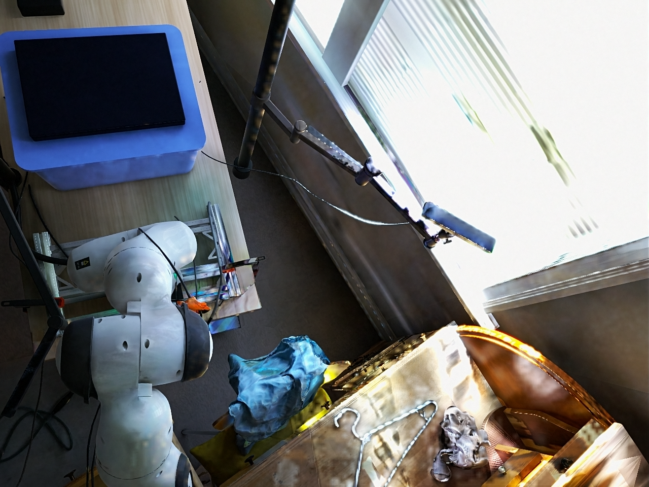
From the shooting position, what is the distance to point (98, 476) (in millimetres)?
1291

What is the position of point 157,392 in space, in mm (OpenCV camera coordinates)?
(-248, 222, 701)

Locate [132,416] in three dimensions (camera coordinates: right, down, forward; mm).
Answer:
(-268, 240, 656)

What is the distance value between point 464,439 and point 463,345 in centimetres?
29.6

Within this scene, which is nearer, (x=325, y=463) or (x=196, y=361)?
(x=196, y=361)

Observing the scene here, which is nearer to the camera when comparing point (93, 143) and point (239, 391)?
point (93, 143)

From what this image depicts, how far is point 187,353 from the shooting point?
70.0 centimetres

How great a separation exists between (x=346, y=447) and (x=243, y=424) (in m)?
0.300

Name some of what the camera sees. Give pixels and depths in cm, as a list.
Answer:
- blue cloth [260, 394]: 125.6 cm
- clothes hanger [365, 439]: 134.7 cm
- crumpled bag [456, 435]: 135.2 cm
- closed laptop [82, 82]: 117.4 cm

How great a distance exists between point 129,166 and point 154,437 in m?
0.829

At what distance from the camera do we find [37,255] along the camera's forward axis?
4.004 feet

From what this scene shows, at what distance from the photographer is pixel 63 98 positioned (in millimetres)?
1151

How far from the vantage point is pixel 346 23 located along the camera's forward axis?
54.08 inches

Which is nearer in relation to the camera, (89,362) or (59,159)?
(89,362)

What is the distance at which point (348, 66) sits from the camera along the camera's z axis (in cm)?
146.4

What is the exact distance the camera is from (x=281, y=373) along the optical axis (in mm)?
1281

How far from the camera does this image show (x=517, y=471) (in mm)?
1207

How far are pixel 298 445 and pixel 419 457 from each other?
36.2 cm
